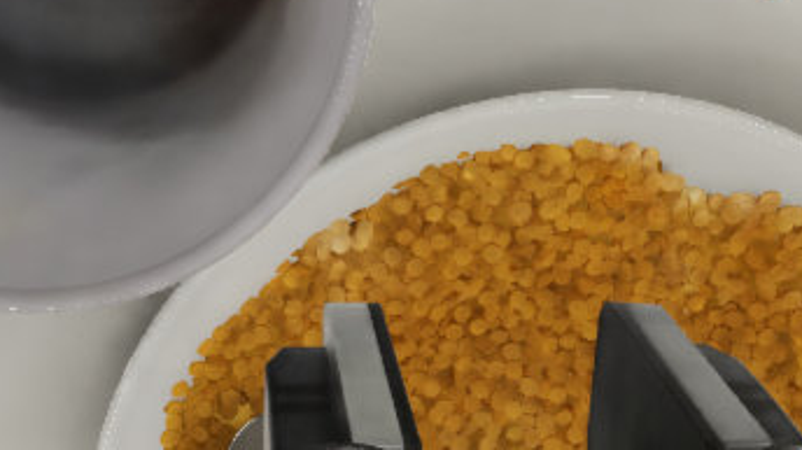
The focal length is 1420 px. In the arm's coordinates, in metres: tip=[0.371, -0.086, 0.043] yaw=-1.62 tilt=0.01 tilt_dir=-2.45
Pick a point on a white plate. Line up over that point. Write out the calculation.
White plate: pixel (728, 136)
Where the gripper would land: (366, 106)
Error right in the picture: about 0.067 m
Error up in the picture: about -0.001 m
Picture right, in the arm's axes = (cos(yaw), sin(yaw)) = (cos(-1.62), sin(-1.62)) = (-0.049, -0.999)
Picture up, in the arm's axes = (-sin(yaw), cos(yaw)) = (0.999, -0.049)
Move = error right * picture right + error up * picture up = 0.067 * (-0.049, -0.999) + (-0.001) * (0.999, -0.049) = (-0.004, -0.067) m
New position = tip + move = (0.371, -0.086) + (-0.004, -0.067) = (0.367, -0.153) m
Distance to move = sqrt((-0.004)^2 + (-0.067)^2) = 0.067 m
Lined up already (within 0.02 m)? 0.067 >= 0.02, so no
